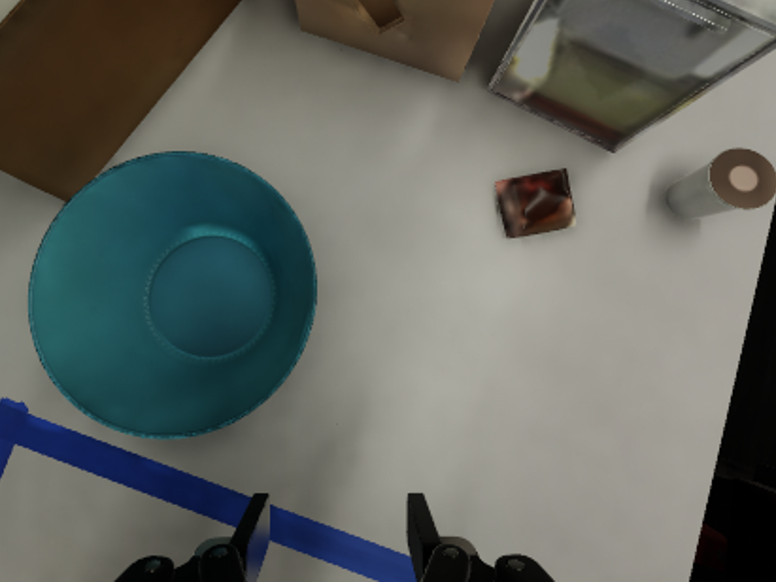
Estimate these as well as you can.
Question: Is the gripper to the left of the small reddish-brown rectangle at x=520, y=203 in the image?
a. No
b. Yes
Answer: b

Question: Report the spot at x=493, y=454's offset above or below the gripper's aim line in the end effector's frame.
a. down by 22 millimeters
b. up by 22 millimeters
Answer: a

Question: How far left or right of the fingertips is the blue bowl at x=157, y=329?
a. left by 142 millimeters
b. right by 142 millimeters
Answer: a

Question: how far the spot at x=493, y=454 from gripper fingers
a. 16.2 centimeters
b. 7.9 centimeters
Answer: a

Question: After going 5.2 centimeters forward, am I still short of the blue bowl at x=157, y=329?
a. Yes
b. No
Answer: a

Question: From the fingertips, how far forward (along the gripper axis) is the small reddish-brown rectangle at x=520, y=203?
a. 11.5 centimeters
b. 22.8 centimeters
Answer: a

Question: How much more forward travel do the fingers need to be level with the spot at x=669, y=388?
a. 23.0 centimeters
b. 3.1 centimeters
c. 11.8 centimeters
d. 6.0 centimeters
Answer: c

